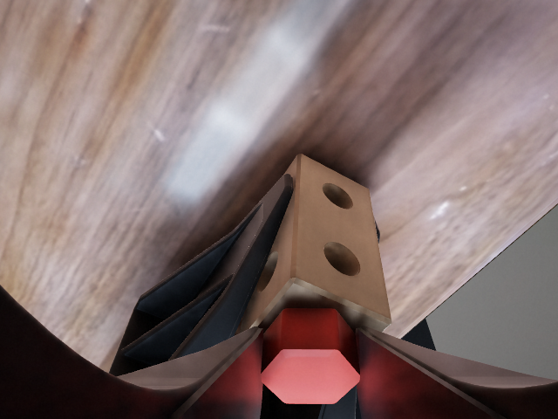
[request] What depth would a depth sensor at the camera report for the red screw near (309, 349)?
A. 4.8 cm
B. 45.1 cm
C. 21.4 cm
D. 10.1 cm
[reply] D.
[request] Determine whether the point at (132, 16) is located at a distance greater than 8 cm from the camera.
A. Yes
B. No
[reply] A.
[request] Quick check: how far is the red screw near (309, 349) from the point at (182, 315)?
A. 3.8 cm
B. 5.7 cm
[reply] B.
